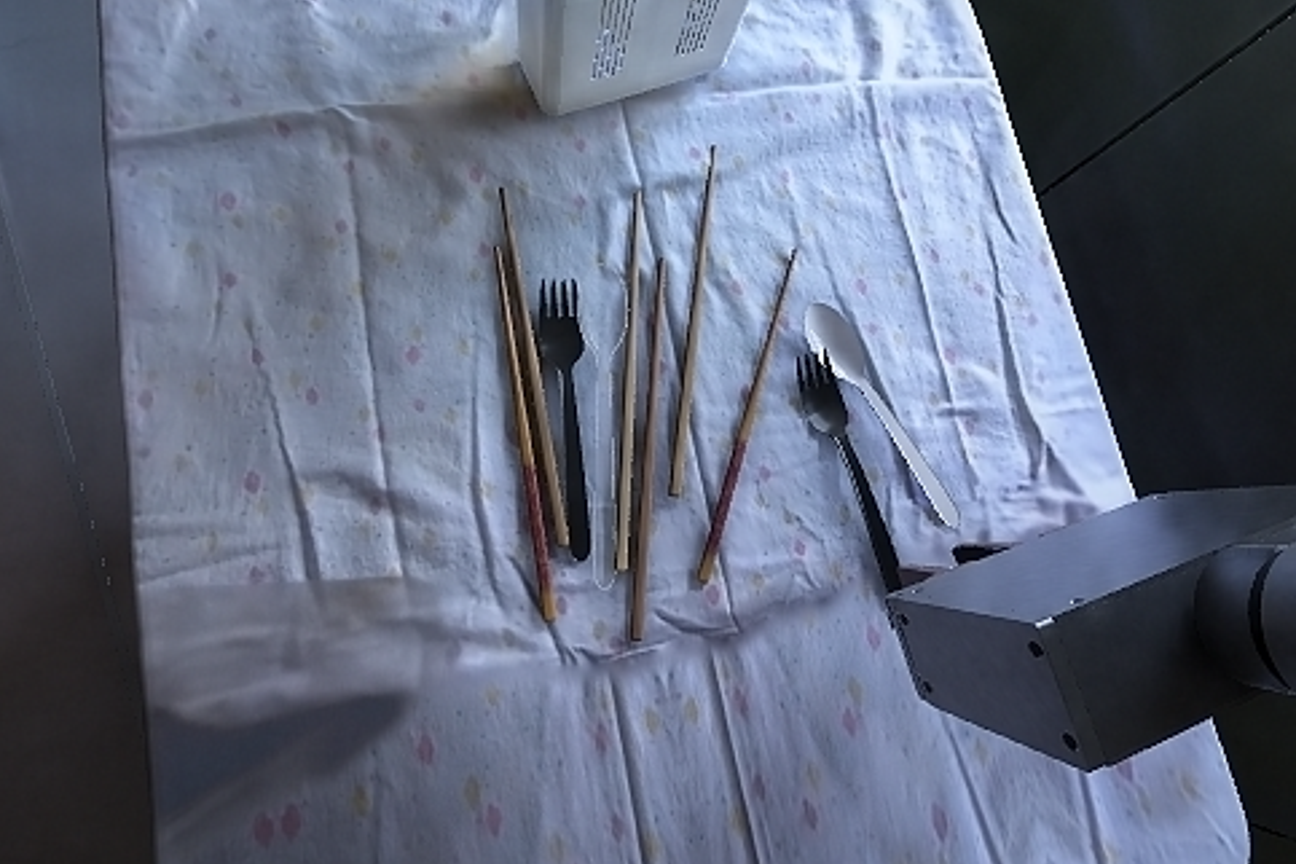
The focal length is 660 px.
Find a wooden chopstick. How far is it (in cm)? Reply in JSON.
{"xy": [543, 419], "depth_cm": 39.8}
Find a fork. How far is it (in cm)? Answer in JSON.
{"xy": [825, 414], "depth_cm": 43.0}
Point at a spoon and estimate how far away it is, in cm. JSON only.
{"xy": [841, 350], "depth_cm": 44.2}
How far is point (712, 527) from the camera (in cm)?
40.0
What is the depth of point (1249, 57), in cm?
60.7
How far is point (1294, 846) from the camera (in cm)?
84.3
